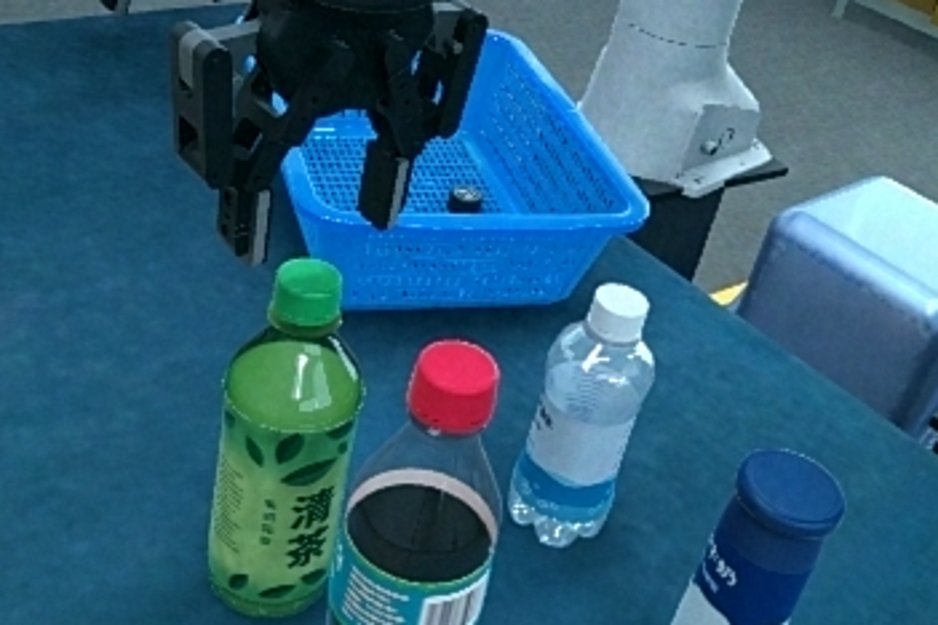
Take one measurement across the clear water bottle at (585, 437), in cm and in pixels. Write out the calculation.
Physical size ≈ 5.4 cm
Endpoints: (534, 422), (625, 449)
Size in pixels = √((625 - 534)² + (449 - 422)²) = 95 px
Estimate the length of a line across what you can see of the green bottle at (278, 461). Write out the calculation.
Physical size ≈ 6.2 cm
Endpoints: (219, 453), (347, 472)
Size in pixels = √((347 - 219)² + (472 - 453)²) = 129 px
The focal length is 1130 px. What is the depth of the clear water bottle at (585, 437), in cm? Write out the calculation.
Depth = focal length · physical size / size in pixels = 1130 · 5.4 / 95 = 64.2 cm
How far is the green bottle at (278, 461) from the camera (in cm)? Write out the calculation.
Depth = focal length · physical size / size in pixels = 1130 · 6.2 / 129 = 54.3 cm
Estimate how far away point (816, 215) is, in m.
1.077
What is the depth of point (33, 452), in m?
0.657
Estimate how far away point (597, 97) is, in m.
1.106
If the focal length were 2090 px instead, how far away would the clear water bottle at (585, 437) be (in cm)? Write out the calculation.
Depth = focal length · physical size / size in pixels = 2090 · 5.4 / 95 = 118.8 cm
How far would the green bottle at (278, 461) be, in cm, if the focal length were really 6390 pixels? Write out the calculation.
Depth = focal length · physical size / size in pixels = 6390 · 6.2 / 129 = 307.1 cm
